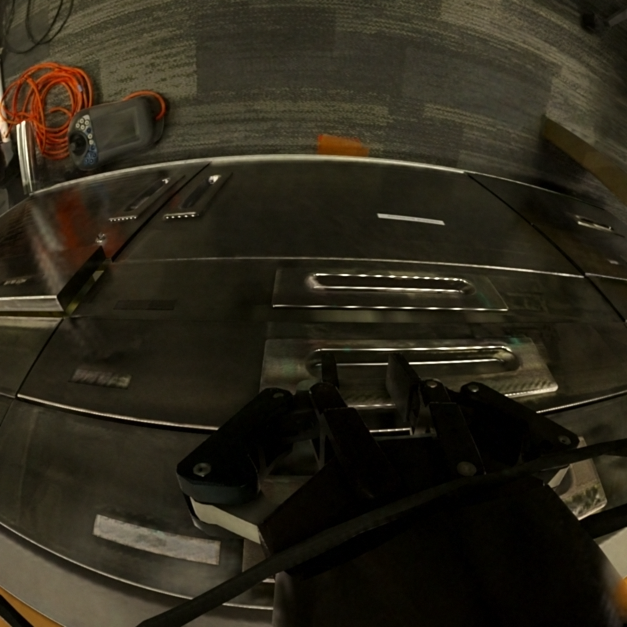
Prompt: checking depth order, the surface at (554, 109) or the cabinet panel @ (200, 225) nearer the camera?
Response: the cabinet panel @ (200, 225)

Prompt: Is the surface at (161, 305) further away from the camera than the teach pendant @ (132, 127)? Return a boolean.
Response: false

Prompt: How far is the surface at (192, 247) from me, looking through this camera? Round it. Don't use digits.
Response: thirty centimetres

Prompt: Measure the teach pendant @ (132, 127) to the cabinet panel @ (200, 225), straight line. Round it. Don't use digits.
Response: fifty-five centimetres

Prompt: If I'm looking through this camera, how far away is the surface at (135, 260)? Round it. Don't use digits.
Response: twenty-nine centimetres

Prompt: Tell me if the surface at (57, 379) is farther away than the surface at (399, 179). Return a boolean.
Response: false

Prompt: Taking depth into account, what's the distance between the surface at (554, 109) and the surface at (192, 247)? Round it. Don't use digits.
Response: one hundred six centimetres

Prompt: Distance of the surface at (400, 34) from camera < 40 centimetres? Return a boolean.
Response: false

